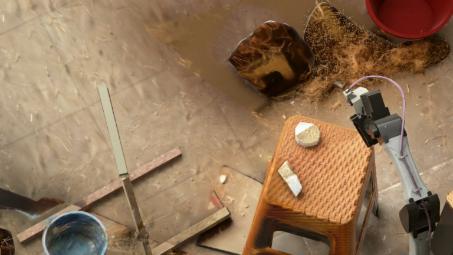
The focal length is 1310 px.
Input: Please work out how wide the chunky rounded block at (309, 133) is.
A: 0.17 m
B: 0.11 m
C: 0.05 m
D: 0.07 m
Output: D
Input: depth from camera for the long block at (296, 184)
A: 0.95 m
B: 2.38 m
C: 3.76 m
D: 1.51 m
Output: C
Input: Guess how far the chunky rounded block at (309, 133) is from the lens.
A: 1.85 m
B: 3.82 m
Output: B
